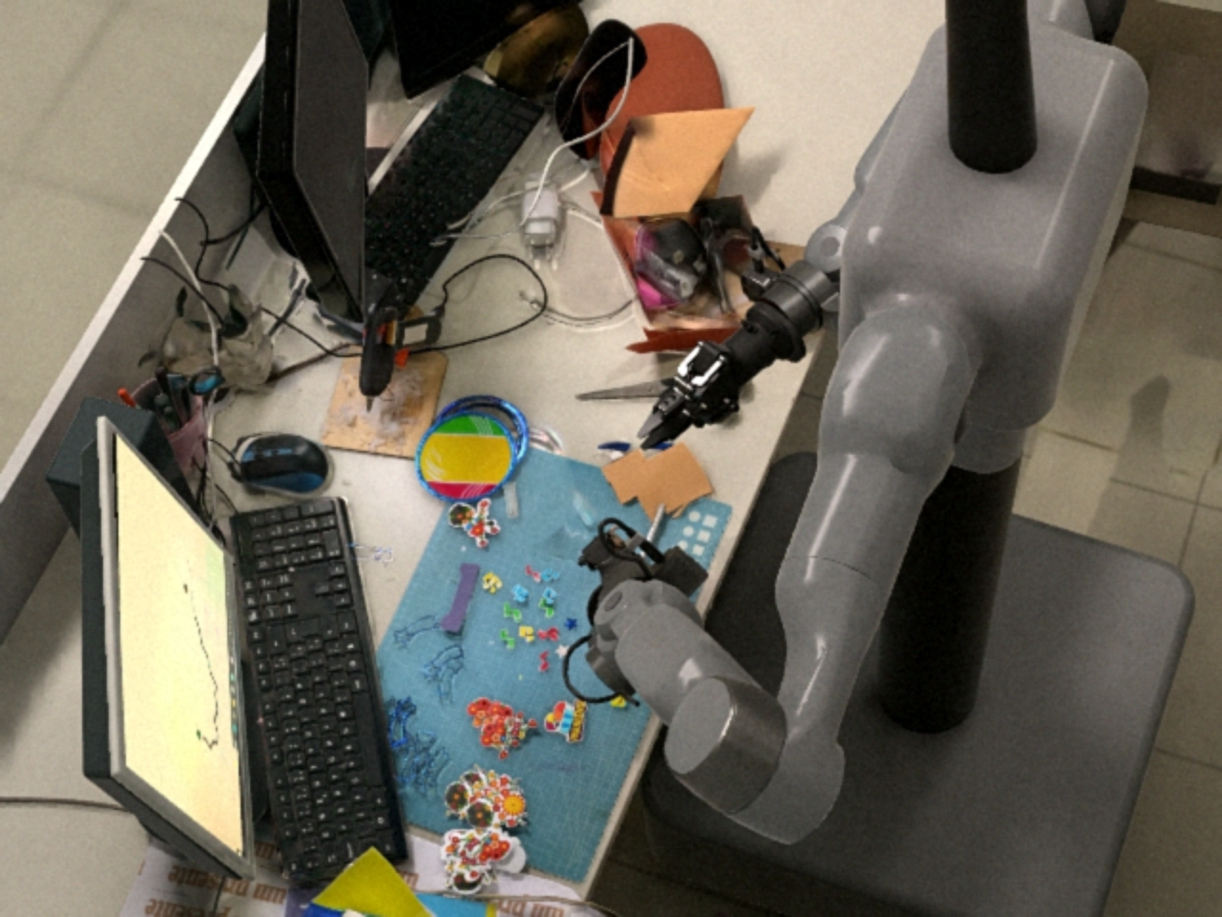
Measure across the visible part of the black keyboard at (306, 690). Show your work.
Physical span ≈ 12.9 cm
Opposite edges: (256, 699), (379, 679)
Span in the image = √((379 − 256)² + (699 − 679)²) = 125 px
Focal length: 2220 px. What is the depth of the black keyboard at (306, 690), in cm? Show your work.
Depth = focal length × physical span ÷ span in the image = 2220 × 12.9 ÷ 125 = 229.1 cm
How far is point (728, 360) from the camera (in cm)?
228.6
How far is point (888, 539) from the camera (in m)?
1.726
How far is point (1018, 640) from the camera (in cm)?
284.8
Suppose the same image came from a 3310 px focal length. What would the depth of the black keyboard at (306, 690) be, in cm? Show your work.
Depth = focal length × physical span ÷ span in the image = 3310 × 12.9 ÷ 125 = 341.6 cm
